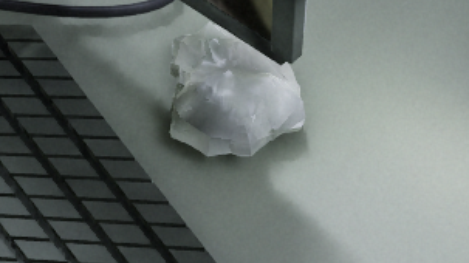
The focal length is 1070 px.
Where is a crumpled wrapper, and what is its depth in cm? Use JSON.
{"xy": [214, 84], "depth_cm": 62.8}
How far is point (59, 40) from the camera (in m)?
0.700
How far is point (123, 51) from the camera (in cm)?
69.3
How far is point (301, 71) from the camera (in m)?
0.679
